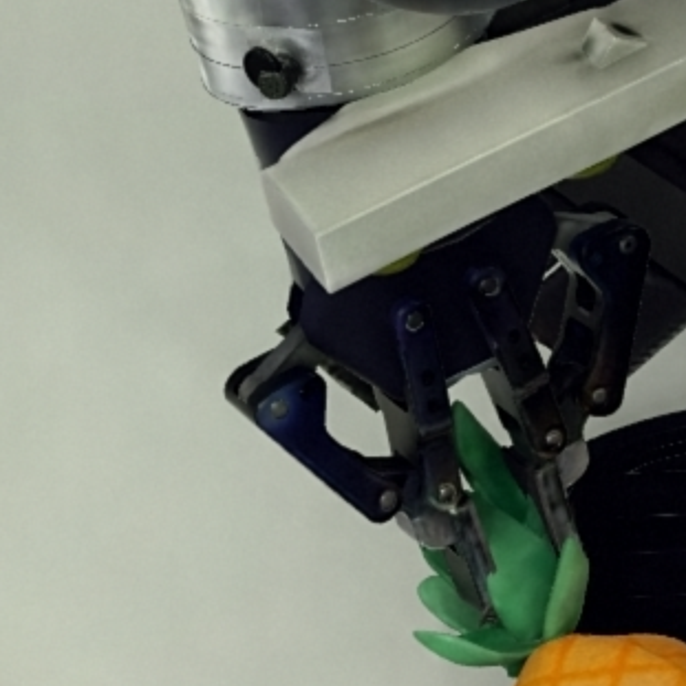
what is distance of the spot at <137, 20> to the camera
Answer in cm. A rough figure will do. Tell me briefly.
That's 196 centimetres.
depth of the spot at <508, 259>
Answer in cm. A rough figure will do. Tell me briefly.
161 centimetres.
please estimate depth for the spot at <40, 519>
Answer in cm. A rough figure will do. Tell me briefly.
The spot at <40, 519> sits about 183 centimetres away.
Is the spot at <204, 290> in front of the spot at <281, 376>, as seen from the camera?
no
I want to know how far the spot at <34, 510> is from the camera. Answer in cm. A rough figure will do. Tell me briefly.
It's about 183 centimetres away.
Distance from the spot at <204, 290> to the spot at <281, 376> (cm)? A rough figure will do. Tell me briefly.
29 centimetres or so.
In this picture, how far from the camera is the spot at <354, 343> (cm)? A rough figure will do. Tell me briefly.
About 160 centimetres.
